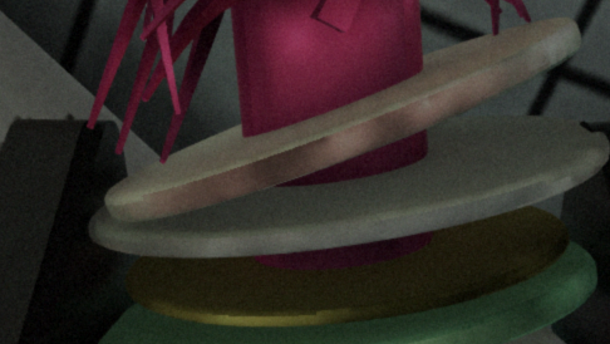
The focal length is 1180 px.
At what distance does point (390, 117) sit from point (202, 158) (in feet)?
0.055

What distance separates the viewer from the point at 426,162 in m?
0.079

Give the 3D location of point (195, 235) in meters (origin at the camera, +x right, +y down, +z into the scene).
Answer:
(-0.006, 0.004, 0.068)

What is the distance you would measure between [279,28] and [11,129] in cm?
2.1

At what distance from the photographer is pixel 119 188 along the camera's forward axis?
0.257 ft

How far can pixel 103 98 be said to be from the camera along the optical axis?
0.228ft

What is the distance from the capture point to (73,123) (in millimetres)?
83

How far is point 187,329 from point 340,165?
1.5cm

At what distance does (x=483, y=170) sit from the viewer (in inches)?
2.90

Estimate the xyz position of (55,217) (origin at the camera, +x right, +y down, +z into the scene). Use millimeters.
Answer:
(-16, 3, 75)

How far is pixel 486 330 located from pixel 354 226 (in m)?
0.011

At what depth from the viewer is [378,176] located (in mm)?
77

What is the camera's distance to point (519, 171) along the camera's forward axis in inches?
2.81

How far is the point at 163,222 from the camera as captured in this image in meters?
0.073
